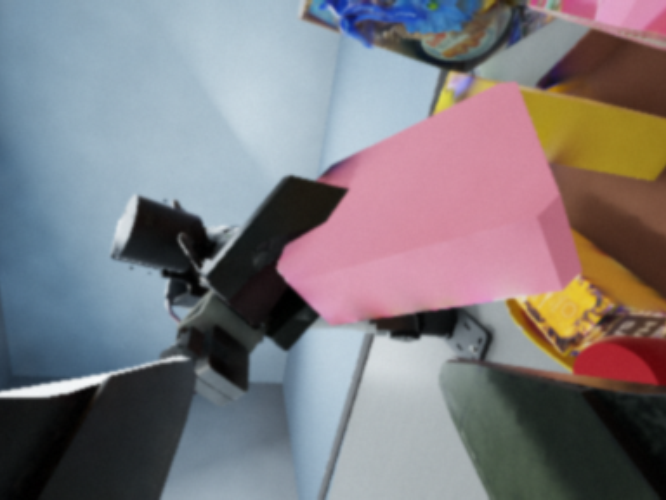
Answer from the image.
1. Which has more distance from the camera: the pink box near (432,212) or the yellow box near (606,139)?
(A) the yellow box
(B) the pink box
A
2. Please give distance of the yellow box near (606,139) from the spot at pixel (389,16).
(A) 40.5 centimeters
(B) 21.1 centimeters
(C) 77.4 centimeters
A
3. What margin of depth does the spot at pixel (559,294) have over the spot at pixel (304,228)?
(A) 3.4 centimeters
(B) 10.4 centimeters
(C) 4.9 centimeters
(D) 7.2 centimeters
B
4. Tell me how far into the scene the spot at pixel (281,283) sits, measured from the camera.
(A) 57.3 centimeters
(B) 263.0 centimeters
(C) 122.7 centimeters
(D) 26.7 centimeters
D
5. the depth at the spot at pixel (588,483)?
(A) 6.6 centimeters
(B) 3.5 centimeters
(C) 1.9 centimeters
A
